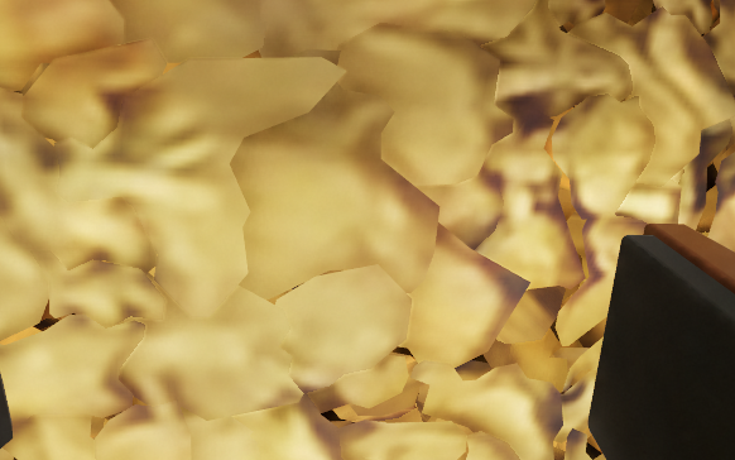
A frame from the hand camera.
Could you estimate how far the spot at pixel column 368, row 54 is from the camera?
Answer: I'd estimate 132mm.
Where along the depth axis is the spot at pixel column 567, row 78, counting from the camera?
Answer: Maybe 143mm.
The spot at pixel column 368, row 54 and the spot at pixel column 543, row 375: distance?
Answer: Estimated: 109mm.
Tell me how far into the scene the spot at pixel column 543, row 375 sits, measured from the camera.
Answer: I'd estimate 177mm.
